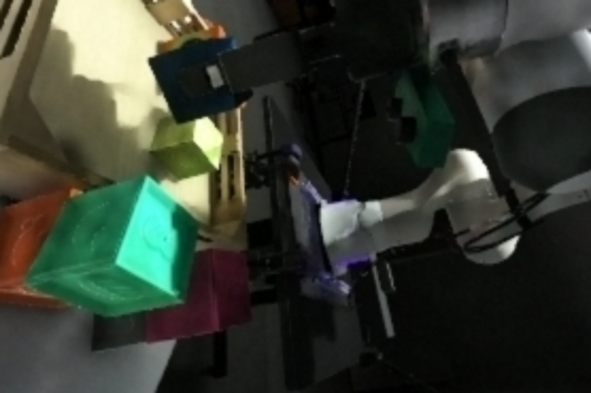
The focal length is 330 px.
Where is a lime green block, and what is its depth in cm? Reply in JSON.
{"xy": [186, 143], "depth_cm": 34.0}
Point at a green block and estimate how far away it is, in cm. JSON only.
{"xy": [130, 221], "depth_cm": 16.3}
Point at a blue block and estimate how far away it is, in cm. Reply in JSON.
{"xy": [200, 49], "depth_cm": 24.3}
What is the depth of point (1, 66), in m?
0.19
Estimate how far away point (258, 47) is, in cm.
20.2
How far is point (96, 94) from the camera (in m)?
0.30
